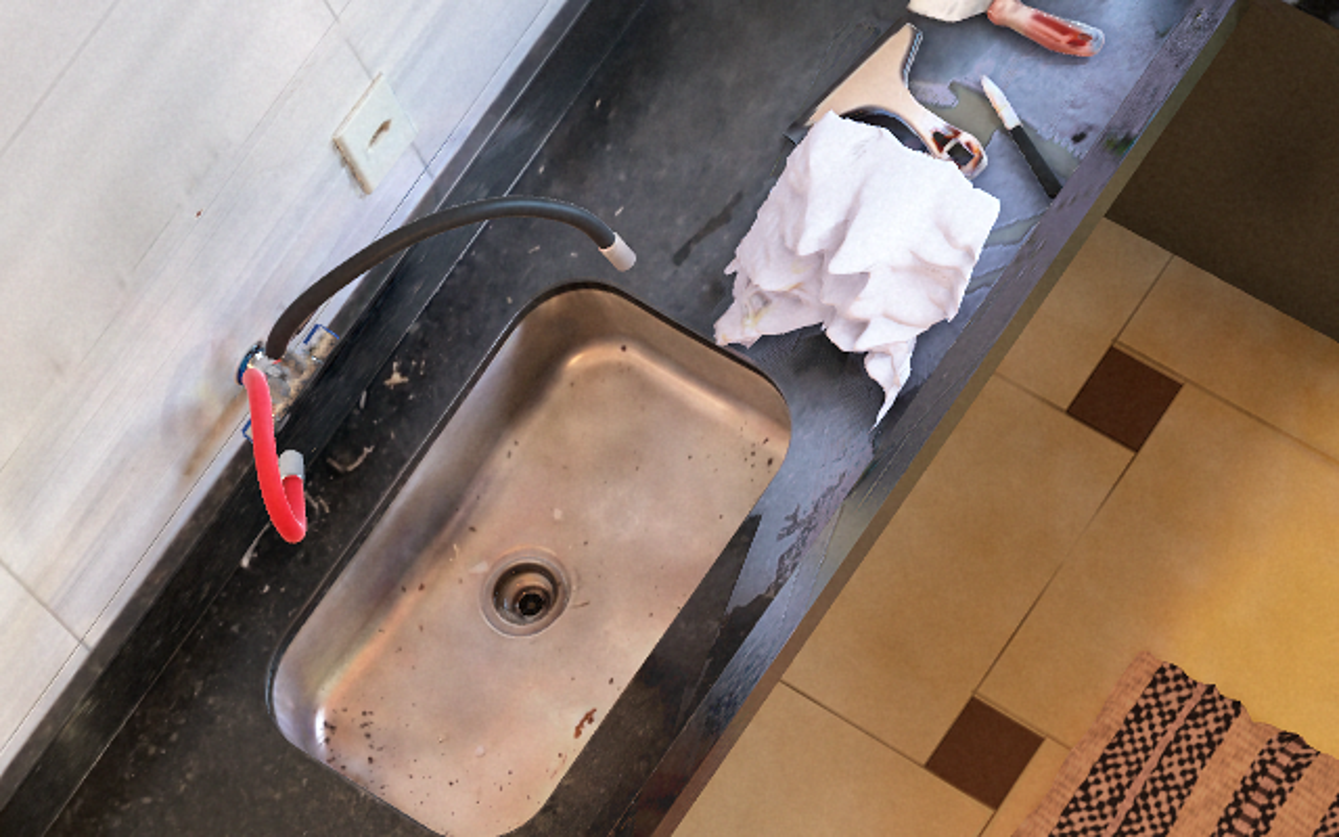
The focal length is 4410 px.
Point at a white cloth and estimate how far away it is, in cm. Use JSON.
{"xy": [892, 208], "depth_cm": 437.9}
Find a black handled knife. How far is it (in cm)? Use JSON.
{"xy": [1022, 141], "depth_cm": 443.2}
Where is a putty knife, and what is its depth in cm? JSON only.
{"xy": [1057, 36], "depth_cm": 445.9}
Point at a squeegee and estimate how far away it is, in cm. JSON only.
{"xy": [888, 80], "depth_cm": 448.7}
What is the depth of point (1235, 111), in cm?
478.0
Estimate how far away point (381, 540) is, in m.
4.487
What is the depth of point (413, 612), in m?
4.576
